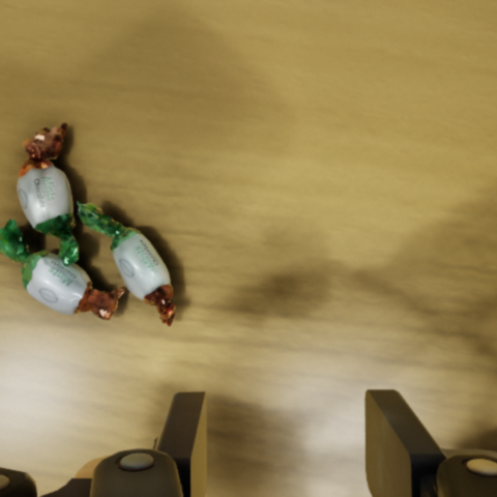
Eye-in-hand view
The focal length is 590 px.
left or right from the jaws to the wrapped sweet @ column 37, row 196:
Left.
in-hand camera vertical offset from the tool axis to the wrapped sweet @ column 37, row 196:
55mm up.
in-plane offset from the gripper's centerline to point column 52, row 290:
83mm to the left; 19mm up.
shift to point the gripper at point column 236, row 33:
14mm to the left; 124mm up.
